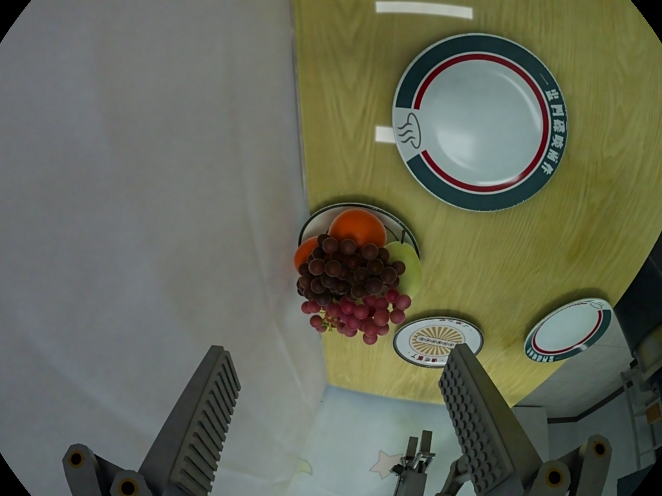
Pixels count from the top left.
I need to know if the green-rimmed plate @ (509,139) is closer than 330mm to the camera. Yes.
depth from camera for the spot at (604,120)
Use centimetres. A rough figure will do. 17cm or so.
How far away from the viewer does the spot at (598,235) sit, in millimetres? 251mm or so.
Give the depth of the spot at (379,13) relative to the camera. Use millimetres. The depth is 198mm.
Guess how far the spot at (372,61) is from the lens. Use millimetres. About 234mm from the camera.
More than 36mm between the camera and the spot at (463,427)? Yes.
